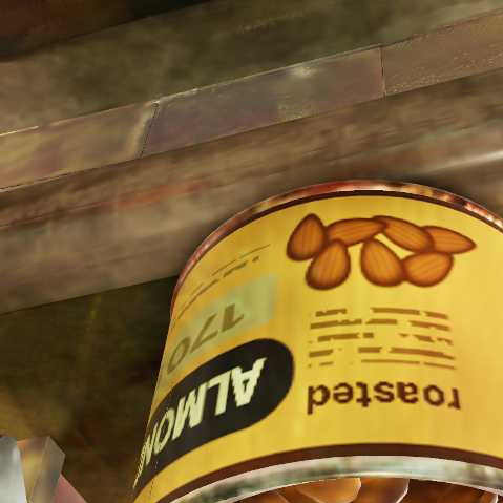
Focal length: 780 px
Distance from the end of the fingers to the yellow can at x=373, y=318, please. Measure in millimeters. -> 20 millimetres from the fingertips.
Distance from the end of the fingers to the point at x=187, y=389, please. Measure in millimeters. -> 34 millimetres from the fingertips.
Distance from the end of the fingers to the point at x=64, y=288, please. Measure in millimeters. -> 88 millimetres from the fingertips.
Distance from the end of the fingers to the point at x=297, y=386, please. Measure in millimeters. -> 13 millimetres from the fingertips.
